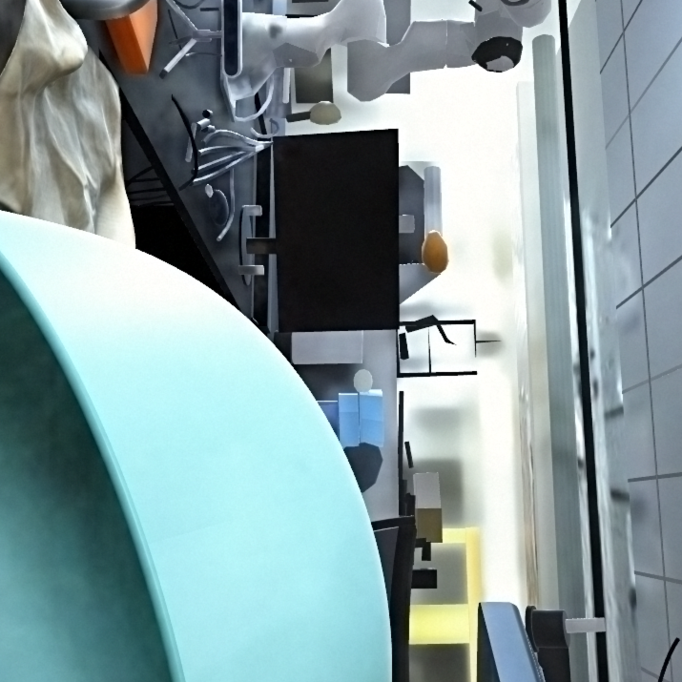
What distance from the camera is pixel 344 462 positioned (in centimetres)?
13.7

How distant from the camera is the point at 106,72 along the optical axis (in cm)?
43.6

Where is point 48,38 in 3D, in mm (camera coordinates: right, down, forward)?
(-117, -121, 320)

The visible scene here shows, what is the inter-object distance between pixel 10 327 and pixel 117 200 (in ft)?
0.833

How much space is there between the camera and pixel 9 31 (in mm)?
323

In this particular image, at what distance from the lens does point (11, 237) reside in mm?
118

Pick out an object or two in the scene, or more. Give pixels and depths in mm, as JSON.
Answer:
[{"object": "beige cloth", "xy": [30, 134], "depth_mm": 322}]

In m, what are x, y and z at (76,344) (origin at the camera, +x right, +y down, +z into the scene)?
(-0.034, 0.001, 0.102)

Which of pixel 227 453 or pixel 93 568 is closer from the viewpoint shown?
pixel 227 453

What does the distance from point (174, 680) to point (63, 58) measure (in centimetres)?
31.3

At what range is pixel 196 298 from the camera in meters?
0.135

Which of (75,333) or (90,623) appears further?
(90,623)

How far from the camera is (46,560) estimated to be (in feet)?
0.759

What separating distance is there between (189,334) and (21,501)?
138 mm

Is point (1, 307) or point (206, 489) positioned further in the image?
point (1, 307)

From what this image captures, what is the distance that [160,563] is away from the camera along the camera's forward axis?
91 millimetres

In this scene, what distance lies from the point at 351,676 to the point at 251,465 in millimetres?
36

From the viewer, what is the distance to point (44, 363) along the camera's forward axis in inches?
8.41
